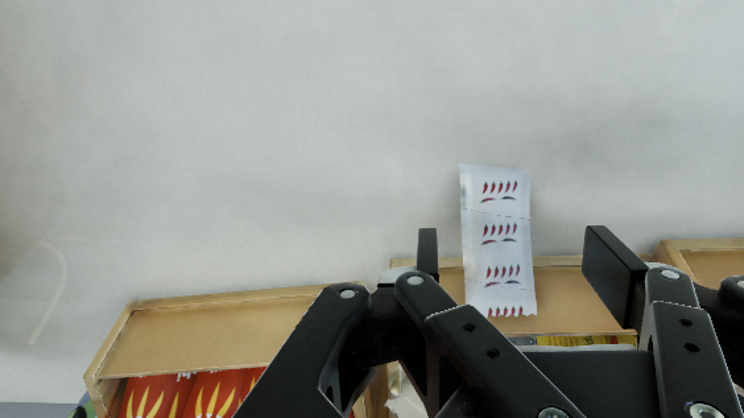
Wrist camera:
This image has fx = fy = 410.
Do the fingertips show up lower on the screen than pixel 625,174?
Yes.
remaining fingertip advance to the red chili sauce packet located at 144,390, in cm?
5.8 cm along the approach axis.
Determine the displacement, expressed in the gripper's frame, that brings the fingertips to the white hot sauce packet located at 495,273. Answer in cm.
You'd move 0.3 cm right, 3.7 cm down and 4.0 cm forward.
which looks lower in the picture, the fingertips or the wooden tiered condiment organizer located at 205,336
The wooden tiered condiment organizer located at 205,336 is lower in the picture.
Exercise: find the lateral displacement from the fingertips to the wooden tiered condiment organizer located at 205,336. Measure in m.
That's 0.171 m left.
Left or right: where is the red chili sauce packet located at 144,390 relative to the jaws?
left
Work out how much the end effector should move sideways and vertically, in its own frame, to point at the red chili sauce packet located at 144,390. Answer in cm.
To line the gripper up with the red chili sauce packet located at 144,390 in its own frame, it should move 21.0 cm left and 12.8 cm down.
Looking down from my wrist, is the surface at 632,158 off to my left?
no
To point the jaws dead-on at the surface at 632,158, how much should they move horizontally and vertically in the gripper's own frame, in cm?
In the tool frame, pointing the fingers straight at the surface at 632,158 calls for a shift of 7.2 cm right and 2.3 cm up.
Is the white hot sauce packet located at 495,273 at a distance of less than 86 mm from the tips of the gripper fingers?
yes
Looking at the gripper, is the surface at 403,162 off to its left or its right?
Left for the surface at 403,162.
